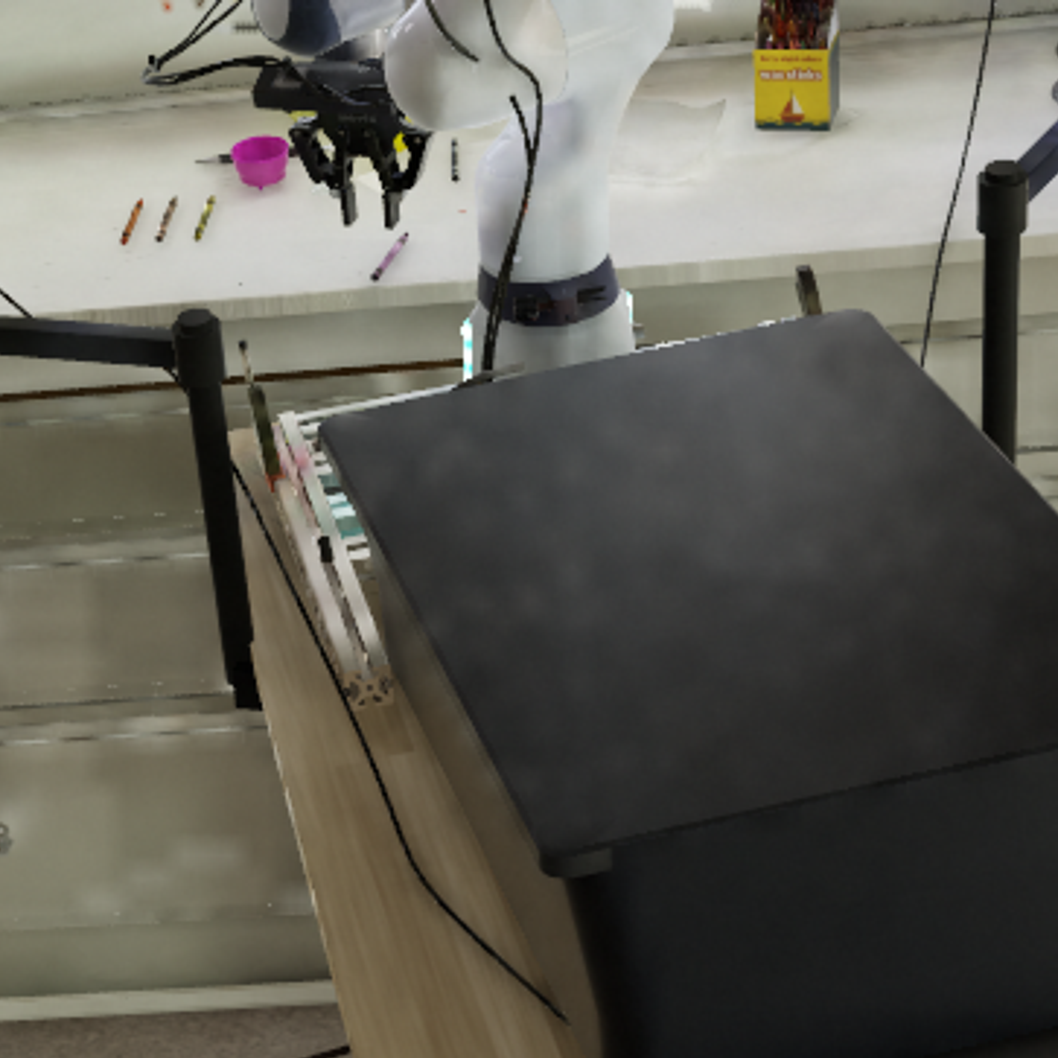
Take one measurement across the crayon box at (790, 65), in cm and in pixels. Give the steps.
True span ≈ 8.0 cm
Endpoints: (755, 65), (838, 65)
Span in the image = 838 - 755 = 83 px
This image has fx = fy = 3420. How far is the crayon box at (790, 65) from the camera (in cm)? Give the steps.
Distance from the camera = focal length × true span / span in the image = 3420 × 8.0 / 83 = 329.6 cm
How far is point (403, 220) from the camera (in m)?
3.304
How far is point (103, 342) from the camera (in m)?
2.684
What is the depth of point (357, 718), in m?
2.703
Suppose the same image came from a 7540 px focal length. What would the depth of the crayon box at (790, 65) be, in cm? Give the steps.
Distance from the camera = focal length × true span / span in the image = 7540 × 8.0 / 83 = 726.7 cm
